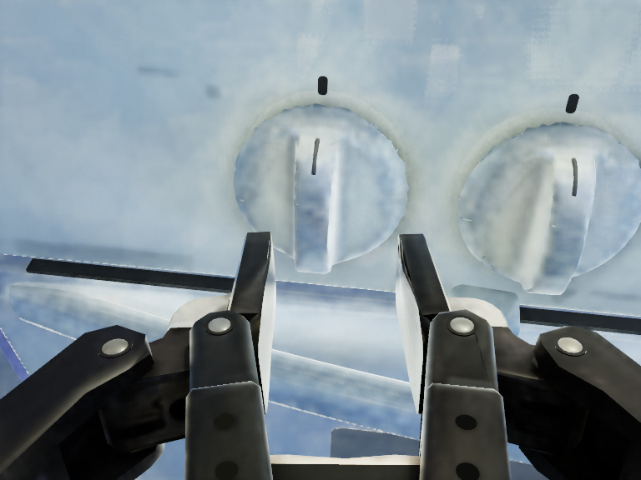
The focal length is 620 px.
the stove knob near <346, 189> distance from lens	19.7 centimeters
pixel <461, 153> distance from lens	19.9 centimeters
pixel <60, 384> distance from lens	10.4 centimeters
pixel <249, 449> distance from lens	8.6 centimeters
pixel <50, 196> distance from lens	22.7 centimeters
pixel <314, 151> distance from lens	18.1 centimeters
